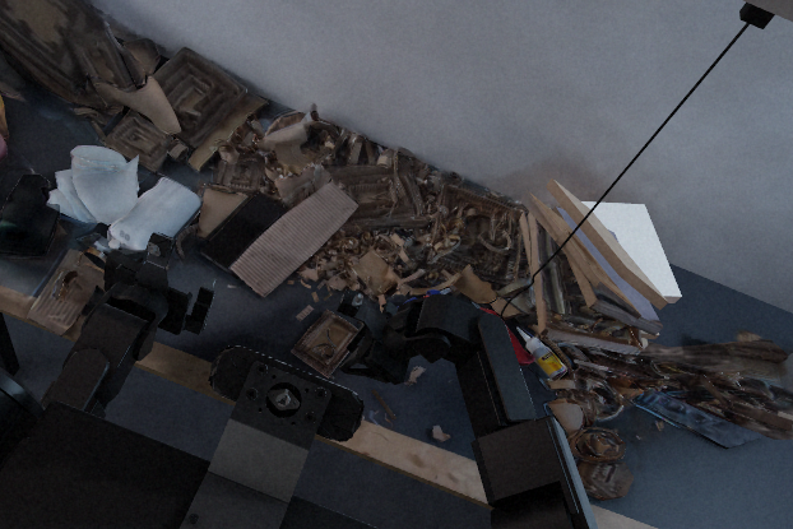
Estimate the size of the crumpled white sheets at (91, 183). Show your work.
True span: about 12.9 cm
Endpoints: (54, 174), (137, 195)
Span in the image = sqrt((137 - 54)^2 + (195 - 174)^2) = 86 px
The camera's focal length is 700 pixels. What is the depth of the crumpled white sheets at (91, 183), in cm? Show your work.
Depth = focal length * true span / span in the image = 700 * 12.9 / 86 = 105.0 cm
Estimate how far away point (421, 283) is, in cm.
119.9
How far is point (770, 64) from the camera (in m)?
1.046
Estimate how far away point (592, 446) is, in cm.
109.6
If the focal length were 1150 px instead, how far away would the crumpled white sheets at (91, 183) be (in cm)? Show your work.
Depth = focal length * true span / span in the image = 1150 * 12.9 / 86 = 172.5 cm
